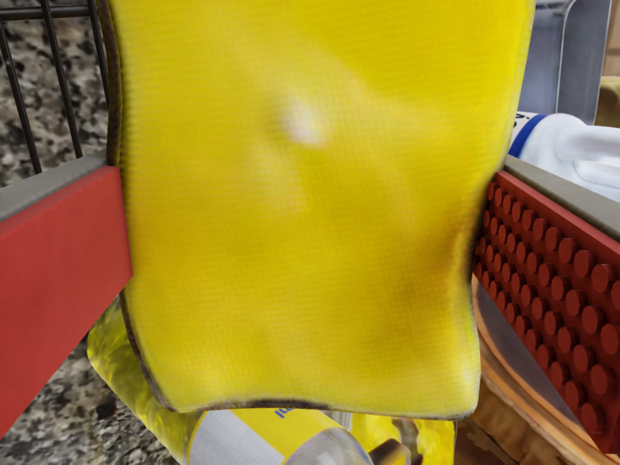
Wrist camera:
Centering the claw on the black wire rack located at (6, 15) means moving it 13.0 cm to the left and 4.4 cm up.
